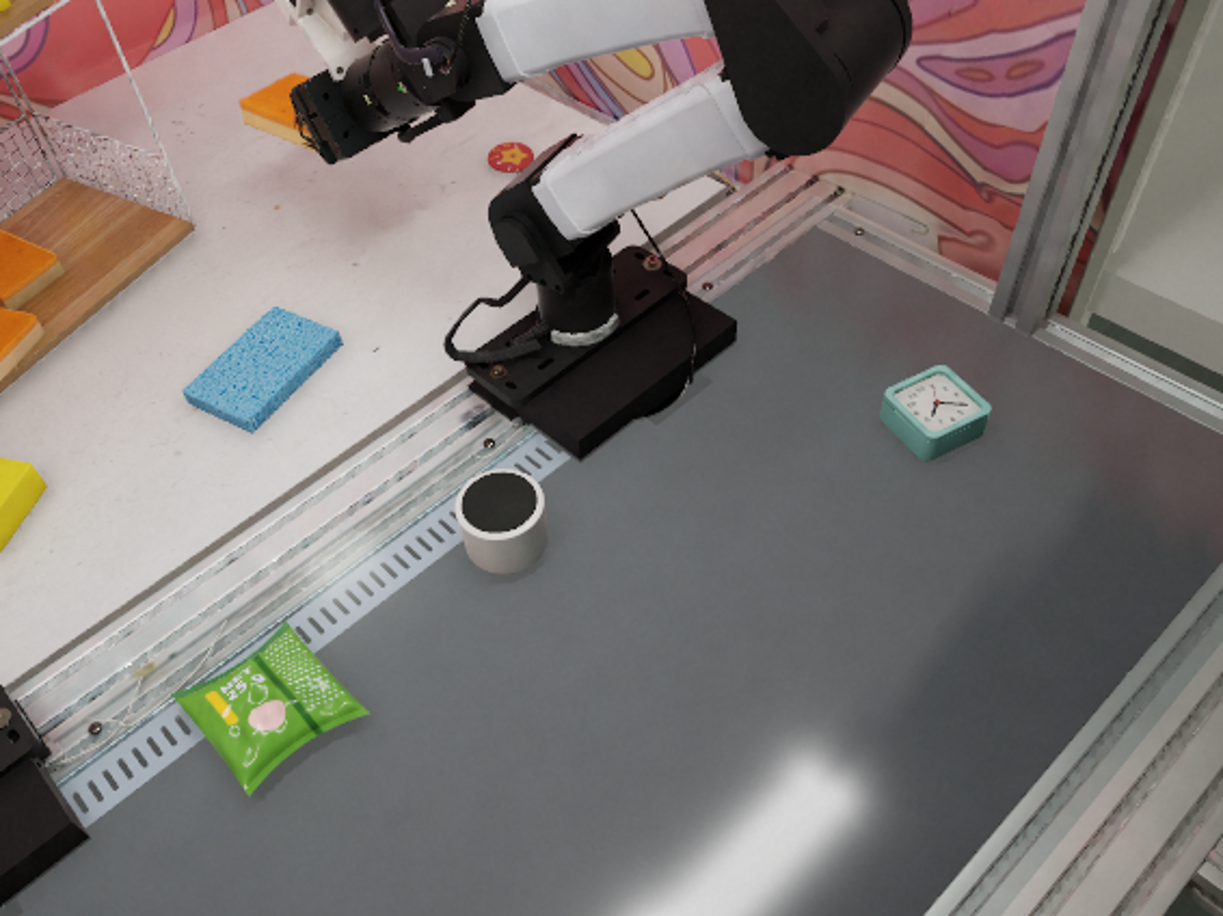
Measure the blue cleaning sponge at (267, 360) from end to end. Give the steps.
Real size ≈ 12.1 cm
Endpoints: (214, 415), (309, 319)
Apparent size = √((309 − 214)² + (415 − 319)²) = 135 px
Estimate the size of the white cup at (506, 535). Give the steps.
Real size ≈ 7.4 cm
Endpoints: (491, 471), (516, 572)
Apparent size = √((516 − 491)² + (572 − 471)²) = 104 px
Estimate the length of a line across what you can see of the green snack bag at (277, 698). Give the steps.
Real size ≈ 8.4 cm
Endpoints: (212, 744), (324, 666)
Apparent size = √((324 − 212)² + (744 − 666)²) = 136 px
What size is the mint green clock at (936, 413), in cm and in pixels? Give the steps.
Real size ≈ 6.5 cm
Endpoints: (903, 380), (965, 442)
Apparent size = √((965 − 903)² + (442 − 380)²) = 88 px
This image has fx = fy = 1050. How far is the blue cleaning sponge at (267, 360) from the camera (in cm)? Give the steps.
Depth = focal length × real size / apparent size = 1050 × 12.1 / 135 = 94.1 cm
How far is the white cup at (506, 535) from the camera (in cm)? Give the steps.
Depth = focal length × real size / apparent size = 1050 × 7.4 / 104 = 74.7 cm
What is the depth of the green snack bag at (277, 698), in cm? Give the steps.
Depth = focal length × real size / apparent size = 1050 × 8.4 / 136 = 64.9 cm
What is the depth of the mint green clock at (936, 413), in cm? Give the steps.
Depth = focal length × real size / apparent size = 1050 × 6.5 / 88 = 77.6 cm
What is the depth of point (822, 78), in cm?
54.1
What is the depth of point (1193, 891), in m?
0.595
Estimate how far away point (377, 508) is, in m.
0.804
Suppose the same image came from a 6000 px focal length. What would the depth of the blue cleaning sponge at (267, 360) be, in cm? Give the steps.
Depth = focal length × real size / apparent size = 6000 × 12.1 / 135 = 537.8 cm
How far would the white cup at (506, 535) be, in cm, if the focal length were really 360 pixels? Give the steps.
Depth = focal length × real size / apparent size = 360 × 7.4 / 104 = 25.6 cm
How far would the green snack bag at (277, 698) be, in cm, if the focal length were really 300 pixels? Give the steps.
Depth = focal length × real size / apparent size = 300 × 8.4 / 136 = 18.5 cm
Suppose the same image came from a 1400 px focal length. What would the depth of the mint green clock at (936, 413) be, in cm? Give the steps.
Depth = focal length × real size / apparent size = 1400 × 6.5 / 88 = 103.4 cm
